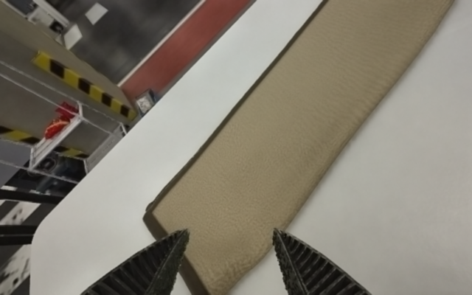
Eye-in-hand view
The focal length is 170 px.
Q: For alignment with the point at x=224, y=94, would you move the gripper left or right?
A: I'm going with left.
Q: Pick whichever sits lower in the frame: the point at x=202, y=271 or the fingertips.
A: In the frame, the point at x=202, y=271 appears lower than the fingertips.
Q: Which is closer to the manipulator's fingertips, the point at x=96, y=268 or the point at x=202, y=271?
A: The point at x=202, y=271 — that one's closer.
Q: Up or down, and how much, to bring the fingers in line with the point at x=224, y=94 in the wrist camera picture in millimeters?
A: Go 70 millimetres up.
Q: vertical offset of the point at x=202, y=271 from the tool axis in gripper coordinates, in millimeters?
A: You'd move 110 millimetres down.
